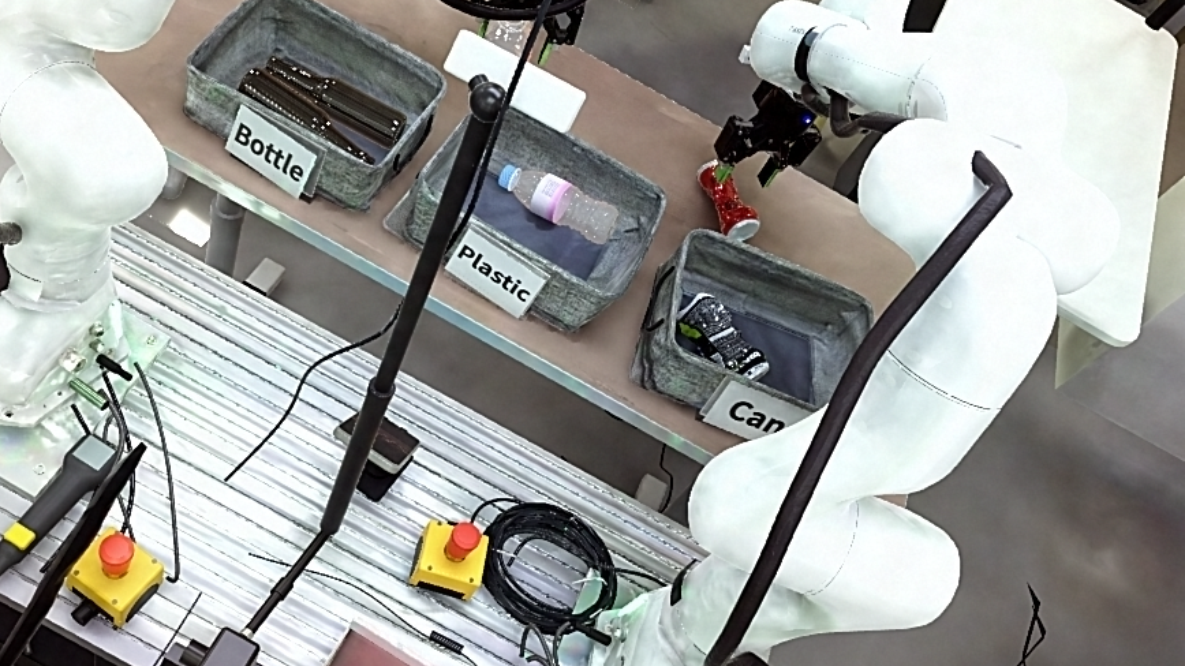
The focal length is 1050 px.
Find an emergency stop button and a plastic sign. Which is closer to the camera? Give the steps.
Emergency stop button: at (108, 560), depth ~ 104.0 cm
Plastic sign: at (508, 272), depth ~ 127.9 cm
Comparison: 104.0 < 127.9
Closer: emergency stop button
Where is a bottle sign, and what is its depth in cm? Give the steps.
Location: (288, 163)
Edge pixels: (232, 127), (318, 177)
Size in the image = sqrt((318 - 232)**2 + (177 - 127)**2) = 99 px
Physical size ~ 12.4 cm
Distance = focal length * physical size / size in the image = 1050 * 12.4 / 99 = 131.5 cm
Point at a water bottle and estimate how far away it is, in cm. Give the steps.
Location: (557, 193)
Edge pixels: (510, 177), (615, 229)
Size in the image = sqrt((615 - 510)**2 + (229 - 177)**2) = 117 px
Physical size ~ 15.7 cm
Distance = focal length * physical size / size in the image = 1050 * 15.7 / 117 = 140.9 cm
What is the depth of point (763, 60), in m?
1.194
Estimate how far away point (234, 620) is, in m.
1.146
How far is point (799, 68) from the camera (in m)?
1.128
